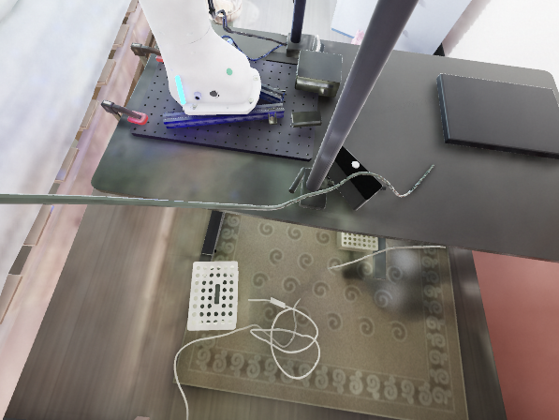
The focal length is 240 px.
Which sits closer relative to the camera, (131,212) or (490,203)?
(490,203)

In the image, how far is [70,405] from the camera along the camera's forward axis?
1094 millimetres

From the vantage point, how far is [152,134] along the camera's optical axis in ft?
1.875

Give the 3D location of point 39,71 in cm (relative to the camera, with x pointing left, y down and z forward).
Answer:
(46.5, -26.8, 43.9)

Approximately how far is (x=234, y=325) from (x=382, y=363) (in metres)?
0.774

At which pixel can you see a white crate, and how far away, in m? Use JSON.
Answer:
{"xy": [212, 308], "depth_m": 1.120}

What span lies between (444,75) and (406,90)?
0.366 feet

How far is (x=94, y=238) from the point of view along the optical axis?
1344mm

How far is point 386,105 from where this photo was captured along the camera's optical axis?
0.666 m

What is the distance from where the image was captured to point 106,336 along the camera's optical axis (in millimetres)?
1193

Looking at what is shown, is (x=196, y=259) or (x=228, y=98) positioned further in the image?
(x=196, y=259)

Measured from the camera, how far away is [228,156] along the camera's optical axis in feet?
1.905

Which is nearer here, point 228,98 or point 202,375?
point 228,98

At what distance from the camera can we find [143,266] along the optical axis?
1314 millimetres

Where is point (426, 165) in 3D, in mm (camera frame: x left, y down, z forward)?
(-365, -112, 609)

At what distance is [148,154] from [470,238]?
77.2cm

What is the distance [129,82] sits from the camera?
0.716 m

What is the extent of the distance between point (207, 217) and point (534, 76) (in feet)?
4.792
